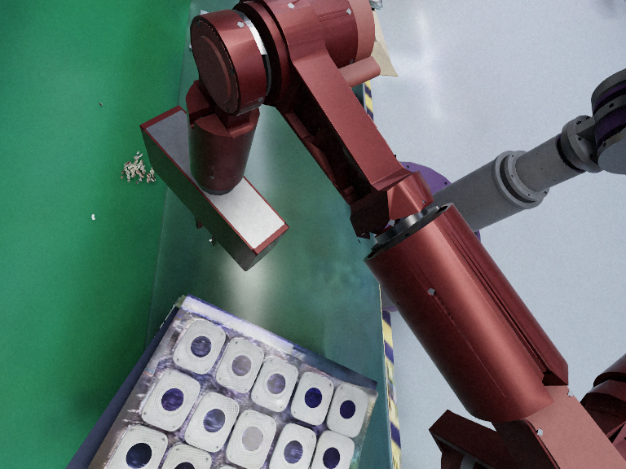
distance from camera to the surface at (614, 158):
0.605 m.
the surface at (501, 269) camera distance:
1.698 m.
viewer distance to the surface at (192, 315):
0.321 m.
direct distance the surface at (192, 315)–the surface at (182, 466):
0.125 m.
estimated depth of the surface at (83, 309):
0.416 m.
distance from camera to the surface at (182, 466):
0.276 m.
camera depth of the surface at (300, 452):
0.307 m.
